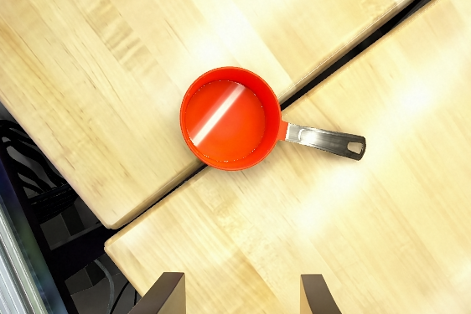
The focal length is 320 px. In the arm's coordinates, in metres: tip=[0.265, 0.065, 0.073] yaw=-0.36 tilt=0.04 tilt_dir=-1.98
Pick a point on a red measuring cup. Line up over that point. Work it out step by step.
Red measuring cup: pixel (233, 102)
Where the gripper would land: (255, 209)
Error right in the image ~ -0.017 m
Error up in the image ~ 0.090 m
Image right, in the arm's axes = (cos(yaw), sin(yaw)) = (cos(-0.36), sin(-0.36)) = (0.936, -0.352)
Image up, in the arm's axes = (-sin(yaw), cos(yaw)) = (0.352, 0.936)
Move = error right * image right + error up * image up = -0.017 * (0.936, -0.352) + 0.090 * (0.352, 0.936) = (0.016, 0.090) m
New position = tip + move = (0.265, 0.065) + (0.016, 0.090) = (0.281, 0.155) m
Length of the move = sqrt(0.016**2 + 0.090**2) = 0.091 m
Lined up before the move (within 0.02 m)? 0.091 >= 0.02, so no
